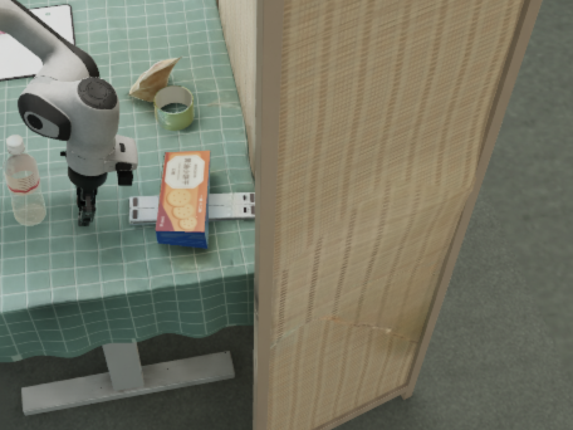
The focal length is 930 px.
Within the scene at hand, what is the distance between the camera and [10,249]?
1.807m

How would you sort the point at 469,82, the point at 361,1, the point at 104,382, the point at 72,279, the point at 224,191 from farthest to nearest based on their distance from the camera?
the point at 104,382 → the point at 224,191 → the point at 72,279 → the point at 469,82 → the point at 361,1

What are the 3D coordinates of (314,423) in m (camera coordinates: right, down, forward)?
(0.069, 0.510, 2.298)

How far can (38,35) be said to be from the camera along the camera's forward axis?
163.5 cm

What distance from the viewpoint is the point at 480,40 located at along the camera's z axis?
1420 millimetres

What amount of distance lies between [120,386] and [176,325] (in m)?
0.607

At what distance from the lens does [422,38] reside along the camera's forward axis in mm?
1338

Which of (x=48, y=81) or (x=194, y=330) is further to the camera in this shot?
(x=194, y=330)

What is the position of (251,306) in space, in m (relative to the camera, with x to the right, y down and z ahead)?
(-0.069, 0.183, 1.872)

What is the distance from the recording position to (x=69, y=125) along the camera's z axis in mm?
1598

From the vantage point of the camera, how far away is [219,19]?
2200mm

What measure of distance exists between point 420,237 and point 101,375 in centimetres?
105.3

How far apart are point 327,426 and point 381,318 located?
447mm

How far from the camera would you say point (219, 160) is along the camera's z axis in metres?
1.947

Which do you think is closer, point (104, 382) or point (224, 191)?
point (224, 191)

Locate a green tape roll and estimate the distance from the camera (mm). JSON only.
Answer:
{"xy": [172, 96], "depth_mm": 2028}

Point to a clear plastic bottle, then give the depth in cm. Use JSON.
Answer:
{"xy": [27, 189], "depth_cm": 175.0}

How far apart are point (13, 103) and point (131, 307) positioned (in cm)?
57.3

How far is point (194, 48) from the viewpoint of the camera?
214.3 cm
